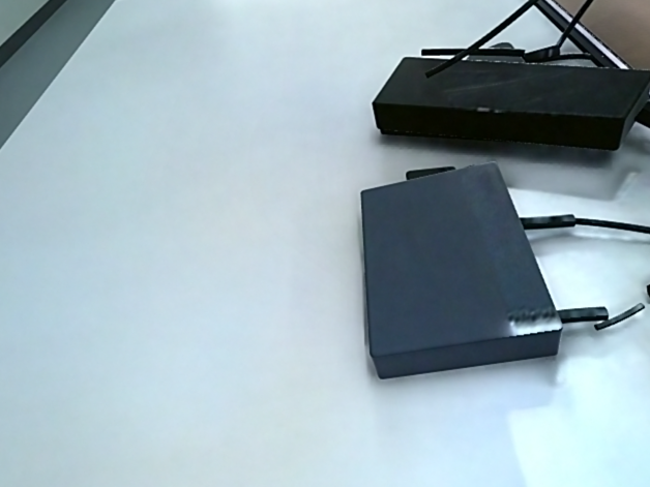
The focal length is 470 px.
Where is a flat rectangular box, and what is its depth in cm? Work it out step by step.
Pixel: (471, 301)
Edges: (365, 280), (535, 257)
Size in the image = sqrt((535 - 365)**2 + (280 - 257)**2) = 172 px
True size ~ 10.7 cm
Depth = focal length * true size / size in the image = 470 * 10.7 / 172 = 29.2 cm
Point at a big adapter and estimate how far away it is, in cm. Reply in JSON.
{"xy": [587, 111], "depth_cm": 35.0}
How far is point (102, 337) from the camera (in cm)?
37.5
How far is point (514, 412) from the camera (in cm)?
26.2
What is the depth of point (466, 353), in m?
0.272
